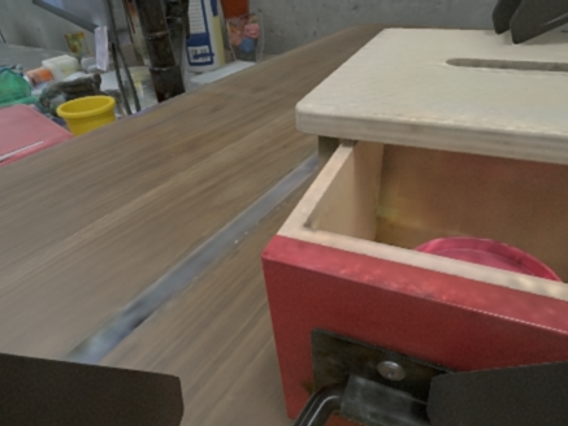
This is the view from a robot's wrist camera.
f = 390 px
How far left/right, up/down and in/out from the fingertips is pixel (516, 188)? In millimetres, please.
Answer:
right 98, up 31, forward 96
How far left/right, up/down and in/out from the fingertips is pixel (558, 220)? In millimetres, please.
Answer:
right 118, up 17, forward 92
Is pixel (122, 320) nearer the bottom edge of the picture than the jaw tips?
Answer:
no
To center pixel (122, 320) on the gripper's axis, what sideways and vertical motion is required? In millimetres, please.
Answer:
left 96, down 43
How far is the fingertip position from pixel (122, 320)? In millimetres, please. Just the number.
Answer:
147
